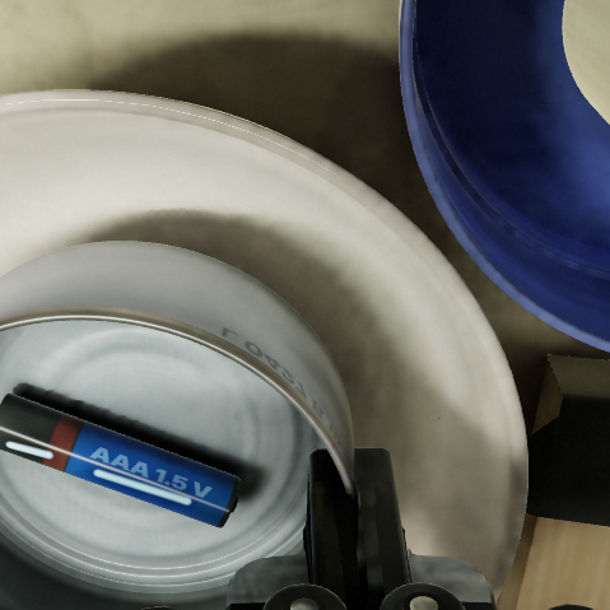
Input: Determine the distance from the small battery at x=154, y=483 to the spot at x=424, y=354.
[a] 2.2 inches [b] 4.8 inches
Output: [a]
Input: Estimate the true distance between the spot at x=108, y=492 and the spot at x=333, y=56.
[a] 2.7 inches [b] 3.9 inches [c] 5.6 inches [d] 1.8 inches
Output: [b]
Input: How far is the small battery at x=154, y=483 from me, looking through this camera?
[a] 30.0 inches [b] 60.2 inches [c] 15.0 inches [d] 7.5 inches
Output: [d]
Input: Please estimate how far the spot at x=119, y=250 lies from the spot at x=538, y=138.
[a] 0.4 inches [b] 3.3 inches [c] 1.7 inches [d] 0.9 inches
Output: [b]
